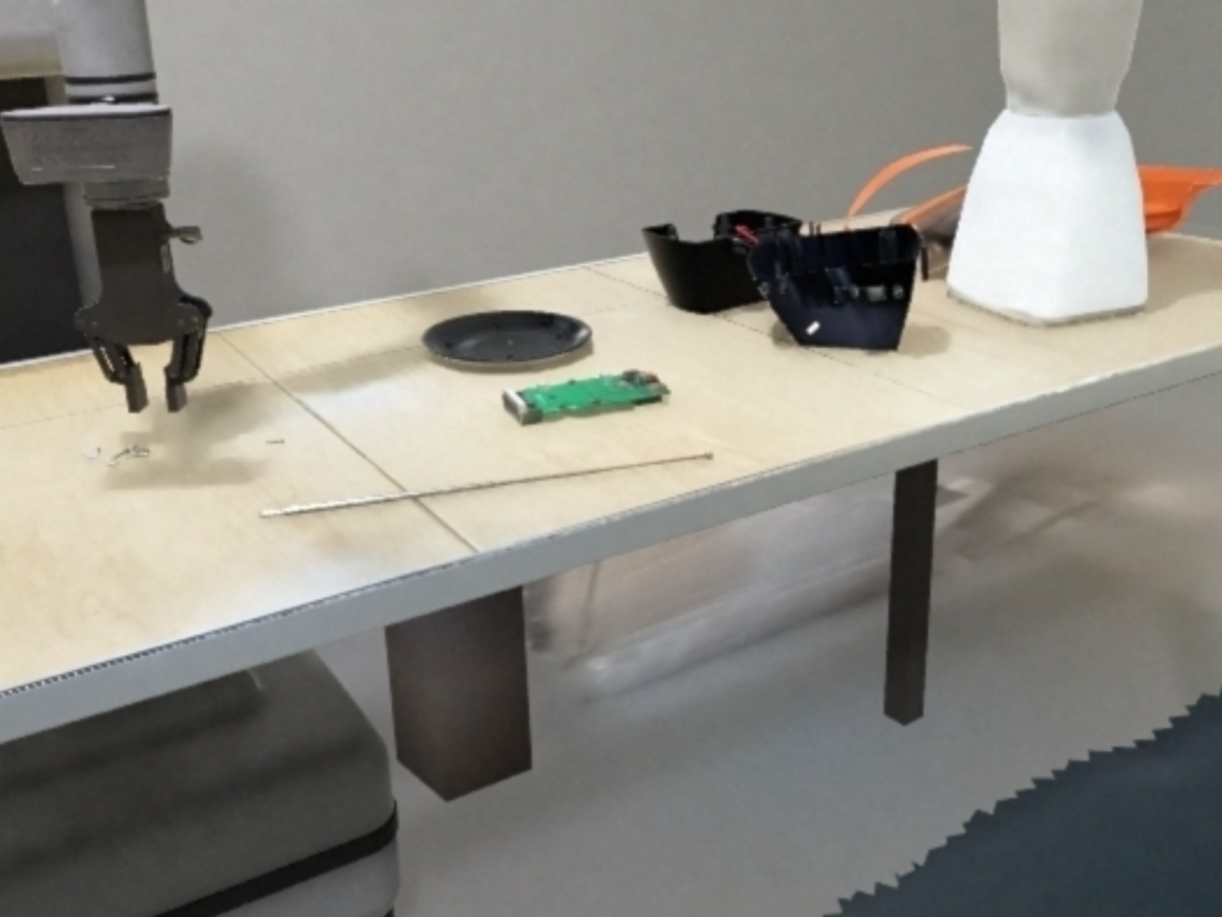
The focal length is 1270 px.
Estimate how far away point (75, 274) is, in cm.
120.2
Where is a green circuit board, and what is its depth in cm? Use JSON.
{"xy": [598, 388], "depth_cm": 97.6}
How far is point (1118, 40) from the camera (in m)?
1.07
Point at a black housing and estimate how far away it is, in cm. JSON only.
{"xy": [843, 278], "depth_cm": 104.3}
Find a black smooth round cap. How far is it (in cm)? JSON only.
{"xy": [546, 332], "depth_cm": 114.6}
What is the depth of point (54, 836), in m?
1.16
